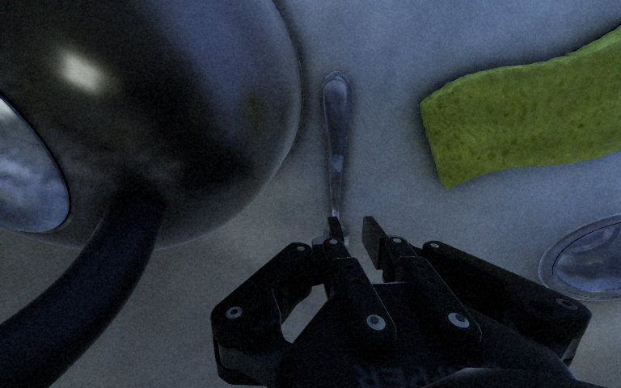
Question: teleop check: sideways distance from claw to the silver fork seen at (335, 124) in inches? Count right as positive.
Answer: -0.3

Question: According to the camera on the gripper, do we move up or down to point at the silver fork seen at (335, 124)?
Answer: up

Question: Determine whether the gripper is lined up with the point at (340, 8) to a tolerance of 2 inches. Reply YES or NO.
Answer: NO

Question: Shift the hand to face the point at (620, 331): how much over and up or down in inches? Positive means right and up.
Answer: [12.1, -5.4]

Question: Which direction, left or right, aligns the end effector with the point at (617, 347)?
Answer: right

Question: how far ahead along the gripper direction is the silver fork seen at (335, 124)
I need it in inches.
Answer: 1.2

Question: Would moving the gripper 1.8 inches in its pointing direction leave it still before the point at (617, 347)? Reply YES or NO.
Answer: NO

